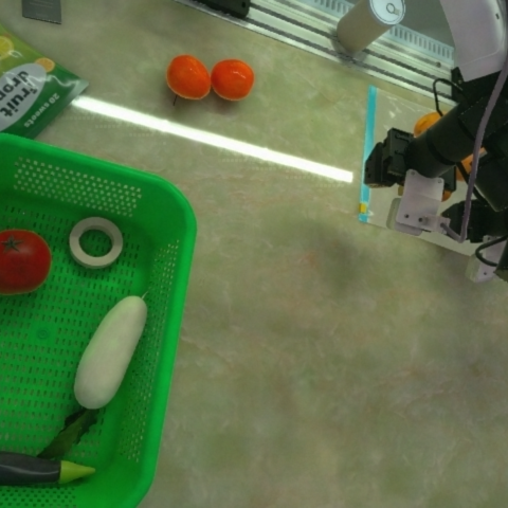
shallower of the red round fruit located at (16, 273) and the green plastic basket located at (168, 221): red round fruit
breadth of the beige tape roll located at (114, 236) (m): 0.060
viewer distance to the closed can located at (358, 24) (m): 0.863
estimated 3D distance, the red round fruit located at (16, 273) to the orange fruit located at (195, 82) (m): 0.332
